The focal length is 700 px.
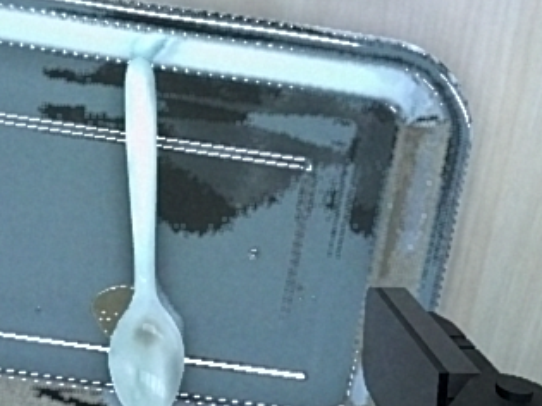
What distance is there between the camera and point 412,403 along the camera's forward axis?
5.10 inches

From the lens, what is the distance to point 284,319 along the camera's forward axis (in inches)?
12.19

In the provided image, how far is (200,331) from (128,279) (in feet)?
0.126

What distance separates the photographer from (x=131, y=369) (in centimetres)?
29.8

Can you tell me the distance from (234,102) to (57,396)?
0.143 meters

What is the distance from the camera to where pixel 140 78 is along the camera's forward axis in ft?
0.867

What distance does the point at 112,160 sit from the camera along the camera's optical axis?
0.277 meters

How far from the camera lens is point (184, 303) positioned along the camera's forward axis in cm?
29.9

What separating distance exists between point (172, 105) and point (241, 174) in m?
0.040

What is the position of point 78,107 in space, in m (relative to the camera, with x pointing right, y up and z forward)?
(-0.077, 0.038, 0.270)

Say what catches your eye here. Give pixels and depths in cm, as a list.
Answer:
- white spoon (138, 369): 30.0 cm

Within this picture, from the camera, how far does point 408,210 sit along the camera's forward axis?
11.59 inches

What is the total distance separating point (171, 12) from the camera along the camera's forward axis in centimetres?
24.8

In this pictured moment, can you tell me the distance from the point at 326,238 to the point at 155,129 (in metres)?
0.086

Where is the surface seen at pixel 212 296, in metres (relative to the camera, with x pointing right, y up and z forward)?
(-0.026, -0.038, 0.300)
